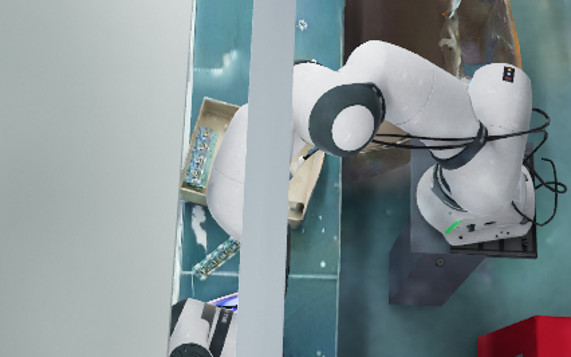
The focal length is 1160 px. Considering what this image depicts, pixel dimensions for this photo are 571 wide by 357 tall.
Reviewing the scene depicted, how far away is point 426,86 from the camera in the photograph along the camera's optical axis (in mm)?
1721

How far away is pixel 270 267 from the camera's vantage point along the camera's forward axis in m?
1.257

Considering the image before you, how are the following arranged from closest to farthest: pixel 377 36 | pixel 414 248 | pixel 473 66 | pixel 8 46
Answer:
1. pixel 8 46
2. pixel 414 248
3. pixel 377 36
4. pixel 473 66

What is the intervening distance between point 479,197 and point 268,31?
0.601 m

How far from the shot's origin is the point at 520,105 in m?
1.847

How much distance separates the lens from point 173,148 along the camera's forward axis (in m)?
1.608

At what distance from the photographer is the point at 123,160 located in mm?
1599

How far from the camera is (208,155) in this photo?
2209 mm

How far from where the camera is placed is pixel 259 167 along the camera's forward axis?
1291 mm

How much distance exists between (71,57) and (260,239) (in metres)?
0.525

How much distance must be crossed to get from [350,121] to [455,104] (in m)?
0.219

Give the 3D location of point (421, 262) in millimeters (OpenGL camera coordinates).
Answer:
(289, -178, -2464)

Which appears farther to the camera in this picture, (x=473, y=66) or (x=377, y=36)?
(x=473, y=66)

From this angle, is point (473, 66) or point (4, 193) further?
point (473, 66)

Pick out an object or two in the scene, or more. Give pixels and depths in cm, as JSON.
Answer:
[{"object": "circuit board strip", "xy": [223, 250], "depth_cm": 218.3}]

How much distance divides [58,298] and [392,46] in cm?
60.8

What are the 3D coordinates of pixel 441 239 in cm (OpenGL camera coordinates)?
(29.5, -11.5, -219.2)

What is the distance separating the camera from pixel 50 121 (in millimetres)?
1611
